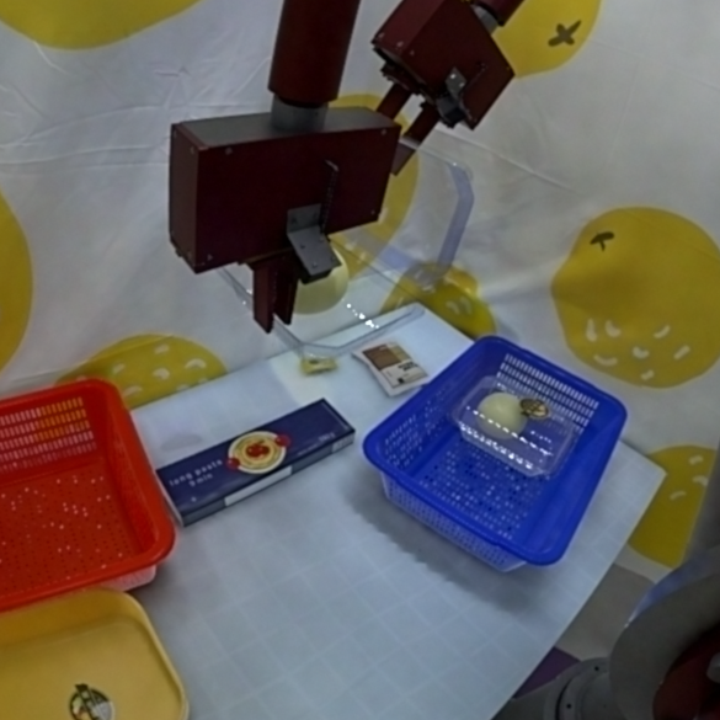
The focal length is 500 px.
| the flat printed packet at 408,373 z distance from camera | 83.7 centimeters. |
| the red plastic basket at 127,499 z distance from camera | 55.4 centimeters. |
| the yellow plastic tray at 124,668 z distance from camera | 42.3 centimeters. |
